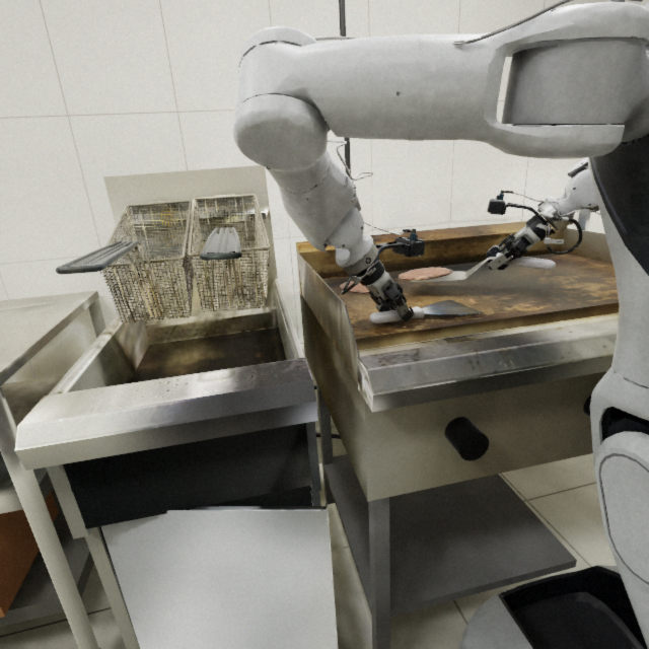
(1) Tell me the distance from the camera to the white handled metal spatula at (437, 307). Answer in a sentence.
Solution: The depth is 36.1 inches.
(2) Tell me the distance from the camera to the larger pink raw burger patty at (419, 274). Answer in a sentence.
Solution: The depth is 41.8 inches.
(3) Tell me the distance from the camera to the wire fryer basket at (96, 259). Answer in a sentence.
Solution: The depth is 22.0 inches.
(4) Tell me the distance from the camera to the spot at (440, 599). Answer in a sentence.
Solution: The depth is 40.3 inches.
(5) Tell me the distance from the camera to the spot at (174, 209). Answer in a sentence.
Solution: The depth is 41.9 inches.
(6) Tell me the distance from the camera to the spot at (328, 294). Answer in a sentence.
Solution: The depth is 33.8 inches.
